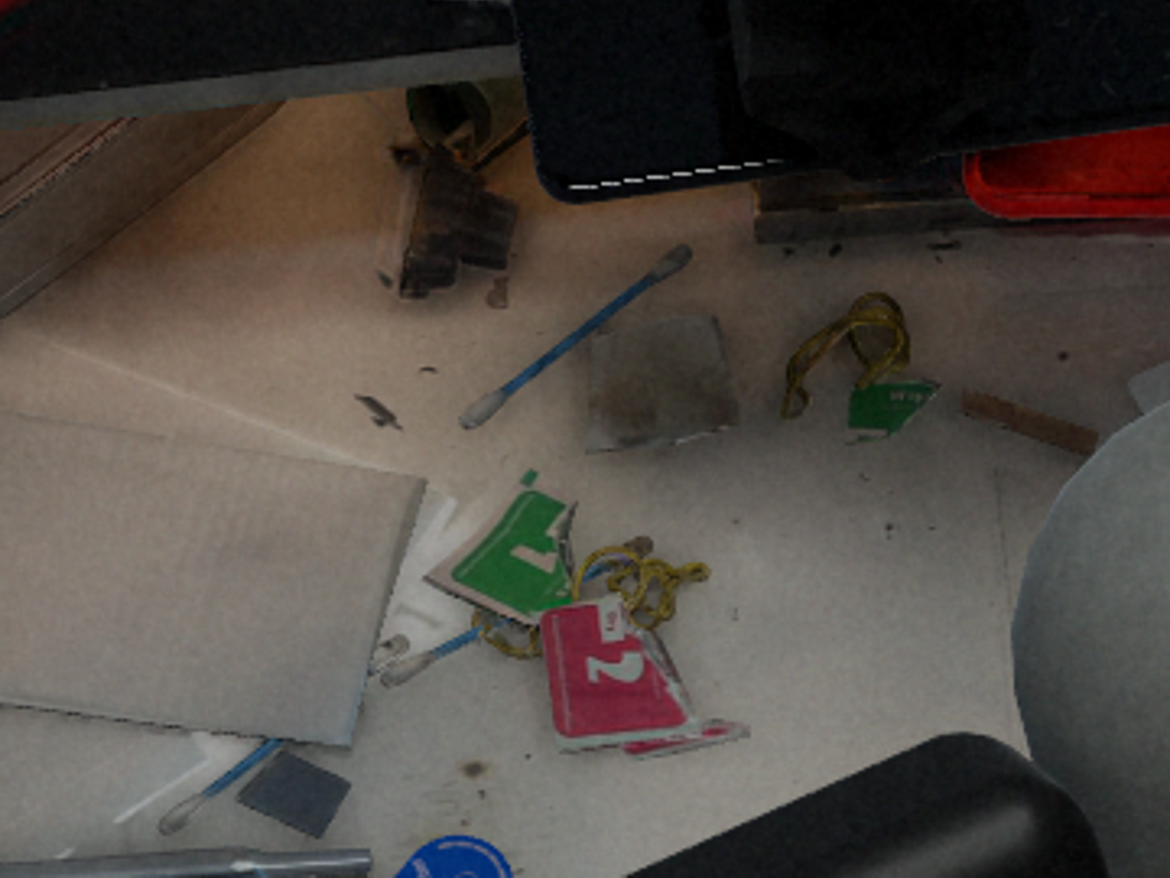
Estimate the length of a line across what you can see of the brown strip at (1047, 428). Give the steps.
Real span: about 3.9 cm
Opposite edges: (960, 400), (1096, 445)
Apparent span = sqrt((1096 - 960)^2 + (445 - 400)^2) = 143 px
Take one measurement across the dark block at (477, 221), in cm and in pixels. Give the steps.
Real span: about 2.9 cm
Opposite edges: (413, 221), (516, 221)
Apparent span = 516 - 413 = 103 px
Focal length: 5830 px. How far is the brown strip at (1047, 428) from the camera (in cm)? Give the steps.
Distance = focal length * real span / apparent span = 5830 * 3.9 / 143 = 159.0 cm
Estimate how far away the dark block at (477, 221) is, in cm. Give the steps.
Distance = focal length * real span / apparent span = 5830 * 2.9 / 103 = 164.1 cm
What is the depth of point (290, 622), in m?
1.549
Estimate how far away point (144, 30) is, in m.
1.478
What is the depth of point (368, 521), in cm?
156.8
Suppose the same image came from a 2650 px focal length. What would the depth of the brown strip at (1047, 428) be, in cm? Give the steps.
Distance = focal length * real span / apparent span = 2650 * 3.9 / 143 = 72.3 cm
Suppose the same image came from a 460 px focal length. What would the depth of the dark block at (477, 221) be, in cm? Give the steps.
Distance = focal length * real span / apparent span = 460 * 2.9 / 103 = 13.0 cm
